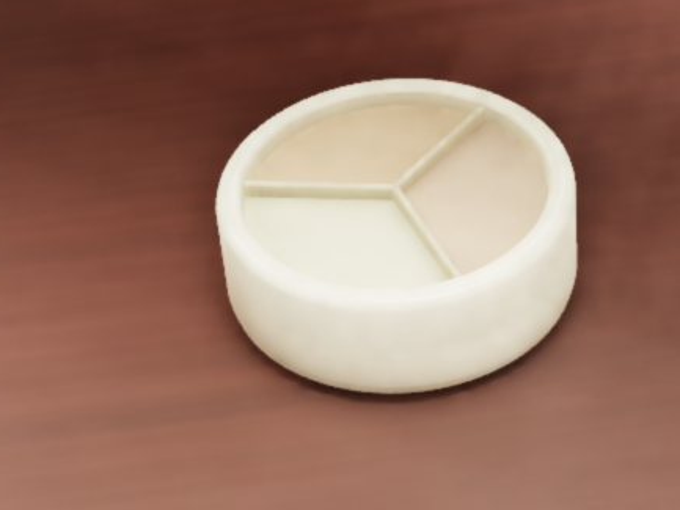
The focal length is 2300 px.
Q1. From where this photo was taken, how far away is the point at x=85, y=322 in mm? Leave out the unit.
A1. 295

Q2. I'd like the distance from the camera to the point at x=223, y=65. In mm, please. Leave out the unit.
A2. 335

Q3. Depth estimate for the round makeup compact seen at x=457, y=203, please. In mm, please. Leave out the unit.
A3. 281

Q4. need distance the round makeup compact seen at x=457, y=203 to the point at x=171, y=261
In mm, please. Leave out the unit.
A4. 43

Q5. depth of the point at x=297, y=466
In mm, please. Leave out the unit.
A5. 273

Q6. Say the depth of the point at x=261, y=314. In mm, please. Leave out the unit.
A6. 280

